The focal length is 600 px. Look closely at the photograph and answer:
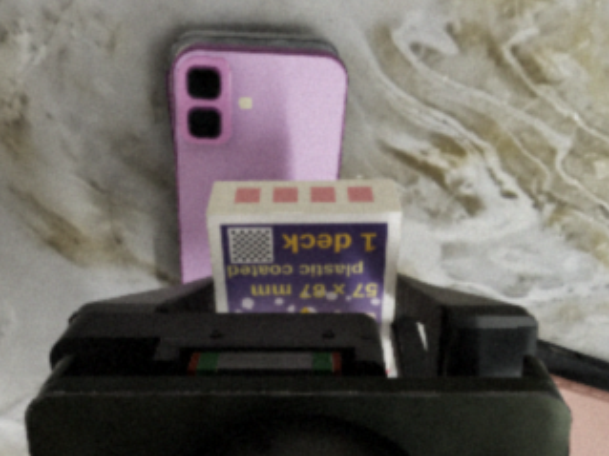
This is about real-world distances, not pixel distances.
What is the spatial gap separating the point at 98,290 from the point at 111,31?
14.7 cm

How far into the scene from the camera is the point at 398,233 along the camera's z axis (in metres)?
0.189

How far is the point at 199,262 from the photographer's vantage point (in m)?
0.289

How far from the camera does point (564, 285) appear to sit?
1.089 ft

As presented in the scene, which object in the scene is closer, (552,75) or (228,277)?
(228,277)

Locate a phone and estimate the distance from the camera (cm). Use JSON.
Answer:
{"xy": [272, 39], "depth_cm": 23.6}

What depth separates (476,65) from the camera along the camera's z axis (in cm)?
25.7

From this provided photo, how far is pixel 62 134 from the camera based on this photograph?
10.92 inches

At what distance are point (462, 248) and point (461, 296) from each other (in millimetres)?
165

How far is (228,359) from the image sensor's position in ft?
0.414

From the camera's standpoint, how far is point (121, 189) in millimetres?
295

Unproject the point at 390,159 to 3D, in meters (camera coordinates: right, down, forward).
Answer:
(0.041, -0.034, 0.285)

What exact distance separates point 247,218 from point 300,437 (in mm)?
86

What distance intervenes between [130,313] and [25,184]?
185 mm

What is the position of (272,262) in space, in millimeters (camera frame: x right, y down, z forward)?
(-10, 10, 196)

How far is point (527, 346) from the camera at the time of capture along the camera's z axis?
14.3cm
